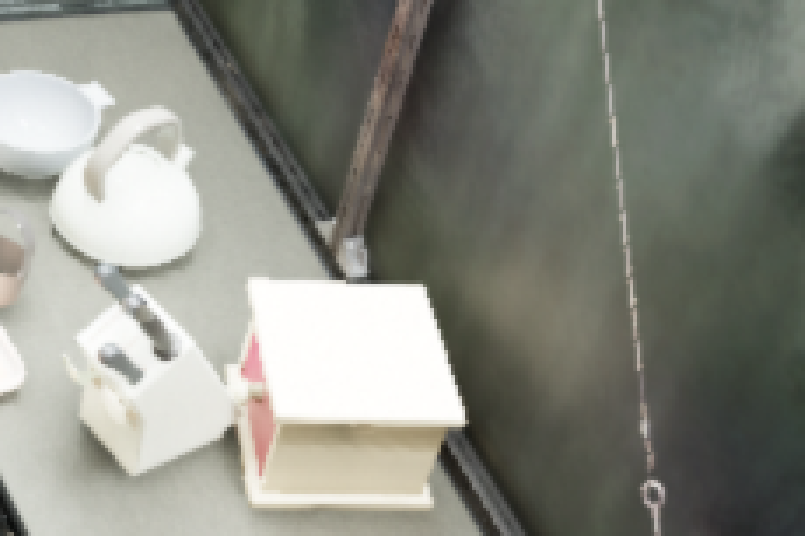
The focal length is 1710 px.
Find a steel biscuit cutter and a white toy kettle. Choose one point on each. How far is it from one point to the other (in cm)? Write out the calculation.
Steel biscuit cutter: pixel (8, 250), depth: about 148.6 cm
White toy kettle: pixel (134, 187), depth: about 151.1 cm
Difference in the image plane: about 12.2 cm
Depth difference = 151.1 - 148.6 = 2.5 cm
Straight-line distance = sqrt(difference in the image plane^2 + depth difference^2) = sqrt(12.2^2 + 2.5^2) = 12.5 cm
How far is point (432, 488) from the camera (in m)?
1.40
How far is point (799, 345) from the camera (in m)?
1.04
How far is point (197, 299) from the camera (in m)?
1.52
